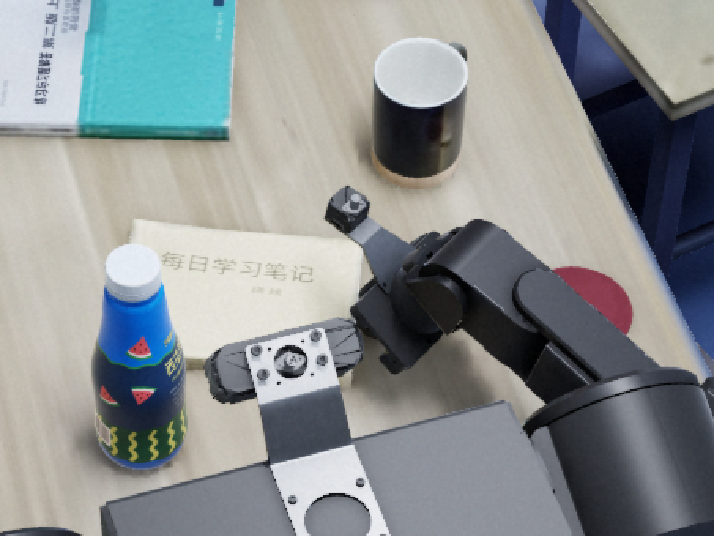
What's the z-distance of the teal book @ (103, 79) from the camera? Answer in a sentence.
The distance between the lens and the teal book @ (103, 79) is 2.51 m.

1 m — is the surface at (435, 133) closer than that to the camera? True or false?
False

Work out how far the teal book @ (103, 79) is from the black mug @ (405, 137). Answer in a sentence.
The distance separating the teal book @ (103, 79) and the black mug @ (405, 137) is roughly 0.28 m.

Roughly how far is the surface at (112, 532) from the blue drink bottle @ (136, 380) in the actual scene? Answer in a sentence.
The real-world distance between the surface at (112, 532) and the blue drink bottle @ (136, 380) is approximately 0.47 m.

